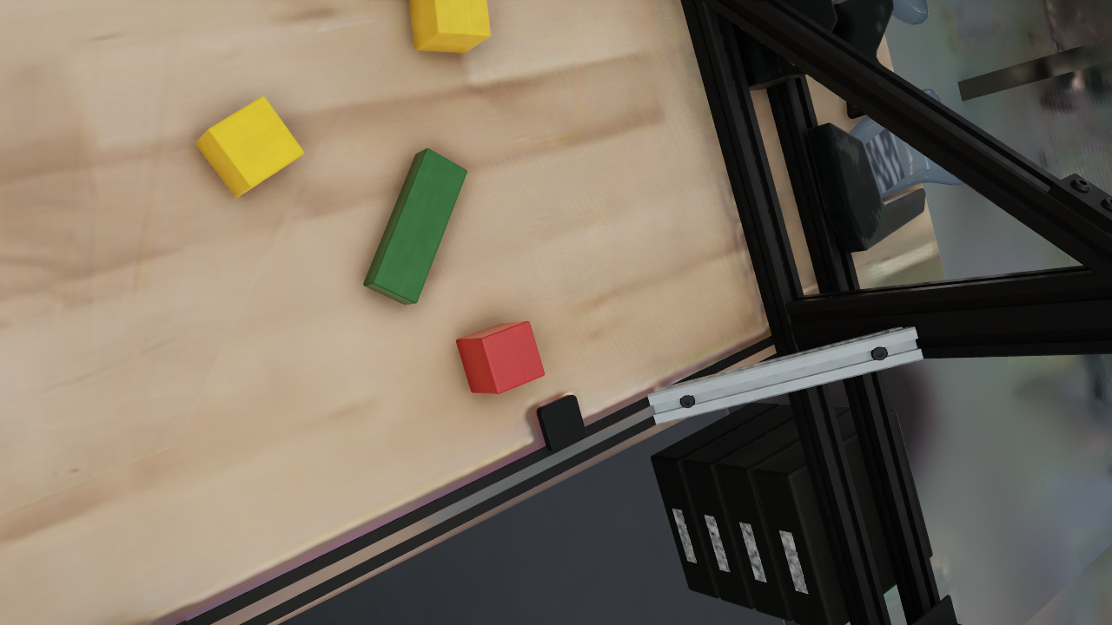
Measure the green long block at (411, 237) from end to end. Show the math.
True size ≈ 7.8 cm
Opposite edges: (388, 297), (444, 157)
Size in the image = √((444 - 388)² + (297 - 157)²) = 151 px
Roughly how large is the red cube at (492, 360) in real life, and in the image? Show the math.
True size ≈ 4.1 cm
Opposite edges: (464, 369), (537, 347)
Size in the image = √((537 - 464)² + (369 - 347)²) = 76 px
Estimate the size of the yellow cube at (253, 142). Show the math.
True size ≈ 3.9 cm
Opposite edges: (214, 169), (283, 123)
Size in the image = √((283 - 214)² + (169 - 123)²) = 83 px
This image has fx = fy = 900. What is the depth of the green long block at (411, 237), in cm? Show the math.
Distance = focal length × true size / size in the image = 900 × 7.8 / 151 = 46.5 cm
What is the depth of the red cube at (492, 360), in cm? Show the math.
Distance = focal length × true size / size in the image = 900 × 4.1 / 76 = 48.6 cm
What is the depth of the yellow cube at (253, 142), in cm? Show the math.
Distance = focal length × true size / size in the image = 900 × 3.9 / 83 = 42.3 cm
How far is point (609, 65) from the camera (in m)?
0.535
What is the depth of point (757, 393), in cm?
52.4
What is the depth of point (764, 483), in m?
0.621
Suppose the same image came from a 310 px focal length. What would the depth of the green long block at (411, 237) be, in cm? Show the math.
Distance = focal length × true size / size in the image = 310 × 7.8 / 151 = 16.0 cm
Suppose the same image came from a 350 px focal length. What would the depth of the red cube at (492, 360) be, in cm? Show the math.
Distance = focal length × true size / size in the image = 350 × 4.1 / 76 = 18.9 cm
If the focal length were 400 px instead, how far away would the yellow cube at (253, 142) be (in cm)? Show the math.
Distance = focal length × true size / size in the image = 400 × 3.9 / 83 = 18.8 cm
